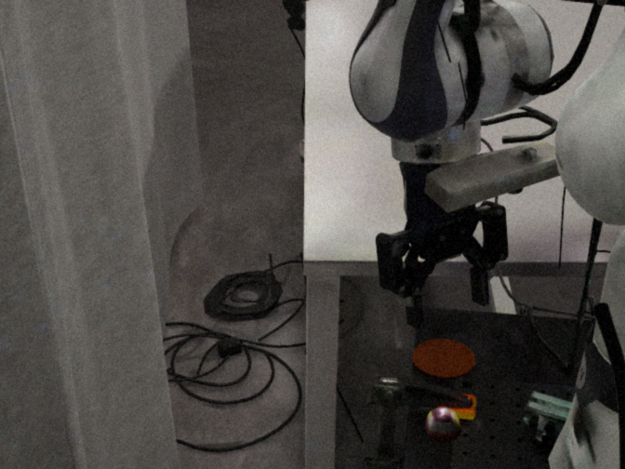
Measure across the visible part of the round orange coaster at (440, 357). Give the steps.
Real size ≈ 6.7 cm
Opposite edges: (412, 359), (475, 359)
Size in the image = 475 - 412 = 63 px
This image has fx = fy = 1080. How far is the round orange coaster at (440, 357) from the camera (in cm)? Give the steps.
Distance from the camera = focal length * real size / size in the image = 1080 * 6.7 / 63 = 114.9 cm
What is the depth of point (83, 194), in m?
1.164
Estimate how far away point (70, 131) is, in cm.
111.9
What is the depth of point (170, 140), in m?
2.753
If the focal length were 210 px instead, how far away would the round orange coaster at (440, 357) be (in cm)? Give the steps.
Distance from the camera = focal length * real size / size in the image = 210 * 6.7 / 63 = 22.3 cm
